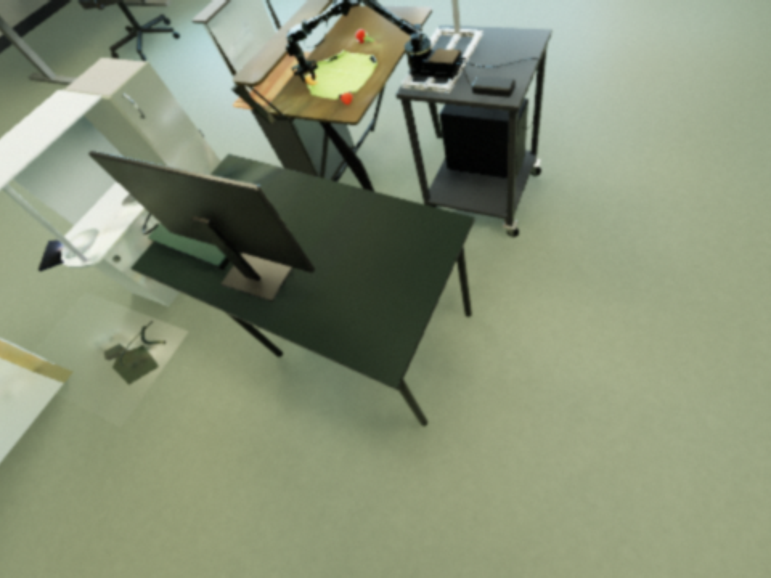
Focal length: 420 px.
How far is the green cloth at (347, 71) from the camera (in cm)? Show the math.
True size: about 30.7 cm
Opposite edges: (309, 89), (375, 58)
Size in pixels = sqrt((375 - 309)^2 + (89 - 58)^2) = 73 px
Distance = focal length * true size / size in pixels = 420 * 30.7 / 73 = 176.6 cm
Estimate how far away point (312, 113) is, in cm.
164.9
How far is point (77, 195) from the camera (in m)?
1.94
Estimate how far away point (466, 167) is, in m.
2.10
